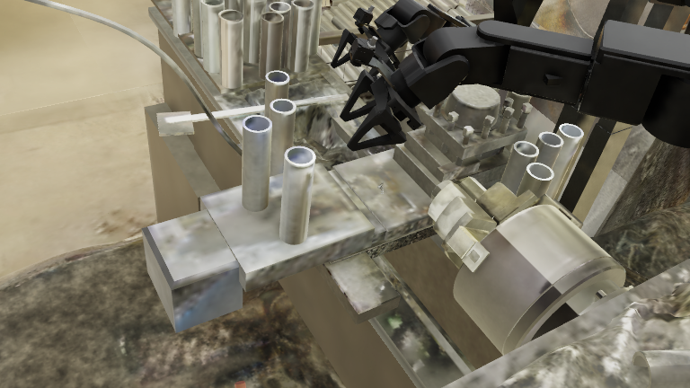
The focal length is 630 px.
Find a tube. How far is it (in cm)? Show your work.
Location: (301, 189)
Opposite edges: (282, 194), (311, 196)
Apparent size = √((311 − 282)² + (196 − 194)²) = 29 px
Physical size ≈ 4.5 cm
Distance from the camera = focal length × physical size ÷ apparent size = 630 × 4.5 ÷ 29 = 97.8 cm
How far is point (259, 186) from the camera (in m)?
1.015
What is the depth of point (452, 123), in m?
1.069
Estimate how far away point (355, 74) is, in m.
2.446
